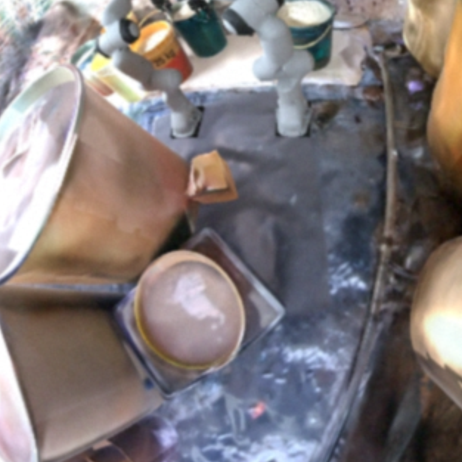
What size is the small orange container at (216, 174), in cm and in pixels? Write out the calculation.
Real span ≈ 23.3 cm
Opposite edges: (199, 155), (212, 202)
Span in pixels = sqrt((212 - 199)^2 + (202 - 155)^2) = 49 px
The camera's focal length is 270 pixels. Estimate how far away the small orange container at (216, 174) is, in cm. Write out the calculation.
Depth = focal length * real span / span in pixels = 270 * 23.3 / 49 = 128.4 cm
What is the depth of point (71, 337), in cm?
72.7
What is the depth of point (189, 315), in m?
0.89
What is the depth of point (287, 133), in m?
1.24
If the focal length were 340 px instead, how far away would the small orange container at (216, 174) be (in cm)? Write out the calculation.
Depth = focal length * real span / span in pixels = 340 * 23.3 / 49 = 161.7 cm
